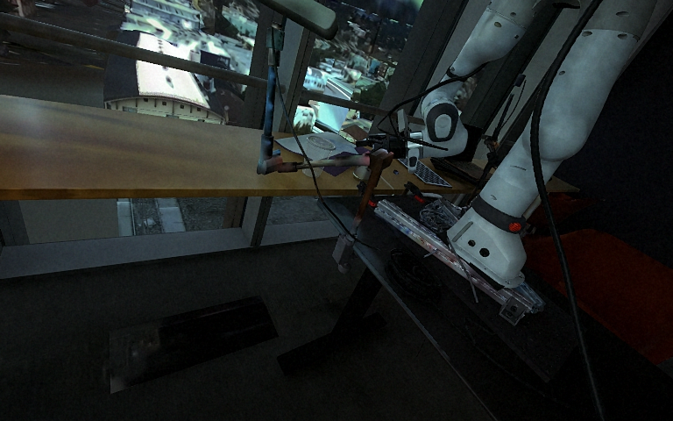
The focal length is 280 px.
> Distance of the checkerboard calibration board at x=422, y=176 from the lens? [centimetres]
Roughly 135.8 centimeters
> Compared with the black cable at x=420, y=289, is the spot at pixel x=165, y=141 closer to the camera? Return a boolean.
False
> Which lies at the greater depth: the spot at pixel x=669, y=275 or the spot at pixel x=445, y=354?
The spot at pixel x=669, y=275
> What depth does the camera see the grey cable at x=445, y=226 at? [centimetres]
Roughly 89.3 centimeters
> What's the depth to the spot at pixel x=235, y=347? [centimetres]
Roughly 114.0 centimeters
> Please report the distance between the lens and the spot at pixel x=430, y=84. [centimetres]
Roughly 178.6 centimeters
